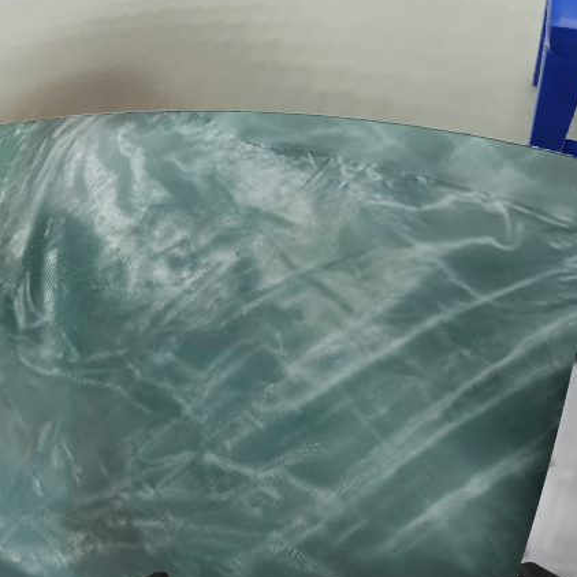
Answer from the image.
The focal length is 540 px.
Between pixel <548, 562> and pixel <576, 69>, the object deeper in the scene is pixel <576, 69>.
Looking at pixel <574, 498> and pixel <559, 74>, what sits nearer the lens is pixel <574, 498>.
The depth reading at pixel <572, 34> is 553 millimeters.
